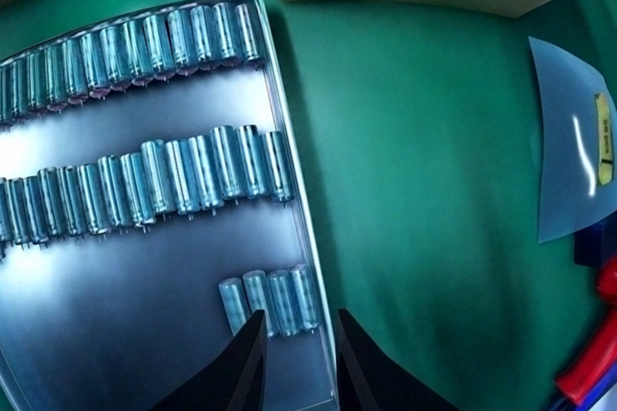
**Question:** What translation, sideways and vertical only, points the jaws at the plastic bag @ [589, 170] in mm?
**Answer:** right: 305, up: 19

**Question:** What translation, sideways and vertical only, points the jaws at pixel [3, 337] in mm?
**Answer:** left: 213, down: 72

**Question:** What translation, sideways and vertical only, points the jaws at pixel [309, 333] in mm?
**Answer:** right: 8, down: 82

**Question:** How big is the sideways gap from the hand to the capacitor @ [229, 287], and which way in mm?
**Answer:** left: 39

**Question:** What's the straight-line gap from fingertip to pixel [157, 285] in mm? Digits only.
**Answer:** 113

